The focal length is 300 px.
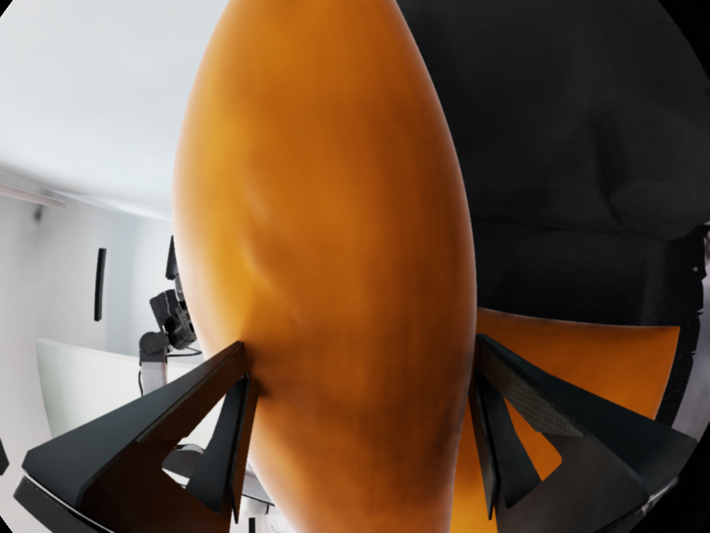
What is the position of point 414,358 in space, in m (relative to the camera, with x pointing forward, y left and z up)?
(0.071, -0.015, -0.023)

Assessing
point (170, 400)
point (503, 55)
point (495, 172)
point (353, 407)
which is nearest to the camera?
point (170, 400)

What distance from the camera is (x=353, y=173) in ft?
0.212

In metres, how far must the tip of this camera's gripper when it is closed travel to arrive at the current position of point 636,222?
0.260

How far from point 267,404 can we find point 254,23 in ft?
0.409

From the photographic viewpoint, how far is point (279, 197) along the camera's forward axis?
0.073 metres

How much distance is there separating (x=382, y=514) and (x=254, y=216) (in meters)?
0.111

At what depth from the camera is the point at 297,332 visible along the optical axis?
0.082 meters

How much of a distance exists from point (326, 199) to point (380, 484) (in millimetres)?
88

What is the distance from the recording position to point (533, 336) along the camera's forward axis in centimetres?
22.4

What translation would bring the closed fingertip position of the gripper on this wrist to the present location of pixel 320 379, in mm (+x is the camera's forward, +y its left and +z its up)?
(-20, 11, -1)

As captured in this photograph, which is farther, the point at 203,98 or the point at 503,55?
the point at 503,55

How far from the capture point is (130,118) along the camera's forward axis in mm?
598

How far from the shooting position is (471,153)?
300 millimetres

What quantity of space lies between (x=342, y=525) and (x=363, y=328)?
0.089m

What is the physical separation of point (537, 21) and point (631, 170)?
0.382ft

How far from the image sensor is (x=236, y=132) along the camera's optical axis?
77 mm

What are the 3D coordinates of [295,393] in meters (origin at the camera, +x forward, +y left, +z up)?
(0.087, 0.019, -0.040)

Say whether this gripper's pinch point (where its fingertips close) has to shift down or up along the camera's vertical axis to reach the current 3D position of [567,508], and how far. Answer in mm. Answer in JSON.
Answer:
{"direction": "down", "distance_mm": 19}

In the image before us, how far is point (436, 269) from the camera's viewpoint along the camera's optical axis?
69 mm

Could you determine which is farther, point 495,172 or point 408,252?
point 495,172

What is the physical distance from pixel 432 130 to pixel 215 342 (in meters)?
0.108

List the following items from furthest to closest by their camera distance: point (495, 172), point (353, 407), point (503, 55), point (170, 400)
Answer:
point (495, 172), point (503, 55), point (353, 407), point (170, 400)

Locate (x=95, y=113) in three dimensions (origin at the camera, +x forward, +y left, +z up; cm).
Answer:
(53.7, 73.3, 43.2)

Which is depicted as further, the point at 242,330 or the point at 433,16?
the point at 433,16

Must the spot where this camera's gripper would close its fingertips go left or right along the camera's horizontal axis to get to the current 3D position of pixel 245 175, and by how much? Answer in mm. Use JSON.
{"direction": "left", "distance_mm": 33}

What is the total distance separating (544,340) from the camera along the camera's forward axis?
0.213 metres
